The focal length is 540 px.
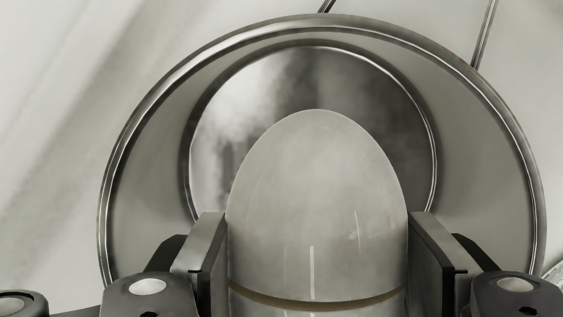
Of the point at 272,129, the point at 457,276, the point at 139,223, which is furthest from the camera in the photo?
the point at 139,223

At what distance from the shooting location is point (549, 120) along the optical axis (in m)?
0.177

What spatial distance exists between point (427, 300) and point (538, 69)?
4.39 inches

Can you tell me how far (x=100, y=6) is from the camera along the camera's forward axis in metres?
0.147

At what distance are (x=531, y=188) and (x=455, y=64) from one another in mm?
31

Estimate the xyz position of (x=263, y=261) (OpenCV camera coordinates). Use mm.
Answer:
(-3, 19, 99)

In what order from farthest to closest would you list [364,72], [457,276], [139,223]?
1. [364,72]
2. [139,223]
3. [457,276]

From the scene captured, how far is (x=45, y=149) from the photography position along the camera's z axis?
156 millimetres

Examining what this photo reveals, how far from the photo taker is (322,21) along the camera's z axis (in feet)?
0.344

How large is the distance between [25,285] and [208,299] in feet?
0.445

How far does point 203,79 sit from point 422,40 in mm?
59

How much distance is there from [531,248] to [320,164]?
0.169 ft

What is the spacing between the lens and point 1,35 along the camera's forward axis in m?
0.179

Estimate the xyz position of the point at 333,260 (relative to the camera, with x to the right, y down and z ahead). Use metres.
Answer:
(0.009, 0.018, 0.096)

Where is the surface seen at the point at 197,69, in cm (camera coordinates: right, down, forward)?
(-1.7, -1.8, 10.8)

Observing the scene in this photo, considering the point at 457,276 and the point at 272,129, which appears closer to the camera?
the point at 457,276

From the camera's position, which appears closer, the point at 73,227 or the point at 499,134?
the point at 499,134

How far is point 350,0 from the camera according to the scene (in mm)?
170

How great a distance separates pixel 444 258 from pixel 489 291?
1.5cm

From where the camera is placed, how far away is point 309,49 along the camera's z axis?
172mm

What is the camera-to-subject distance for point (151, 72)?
0.173m

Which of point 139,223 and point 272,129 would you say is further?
point 139,223

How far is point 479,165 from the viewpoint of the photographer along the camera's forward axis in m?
0.140
